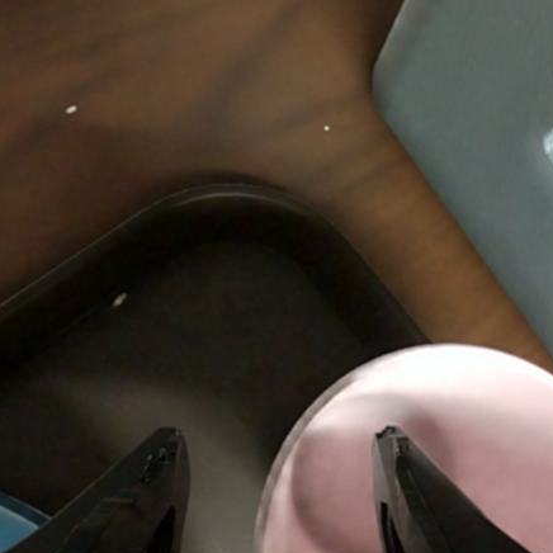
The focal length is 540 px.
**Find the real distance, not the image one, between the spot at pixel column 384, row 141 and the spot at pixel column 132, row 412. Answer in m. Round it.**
Roughly 0.14 m.

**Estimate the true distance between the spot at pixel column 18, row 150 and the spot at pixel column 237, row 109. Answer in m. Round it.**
~0.08 m

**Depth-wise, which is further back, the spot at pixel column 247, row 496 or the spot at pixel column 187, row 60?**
The spot at pixel column 187, row 60 is farther.

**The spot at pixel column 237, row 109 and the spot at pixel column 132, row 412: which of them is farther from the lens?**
Farther: the spot at pixel column 237, row 109

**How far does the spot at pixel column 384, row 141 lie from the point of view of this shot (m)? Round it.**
It's about 0.21 m away.

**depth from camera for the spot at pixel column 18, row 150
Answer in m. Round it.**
Looks like 0.20 m.

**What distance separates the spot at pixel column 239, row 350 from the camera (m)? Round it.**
The camera is 0.19 m from the spot at pixel column 239, row 350.

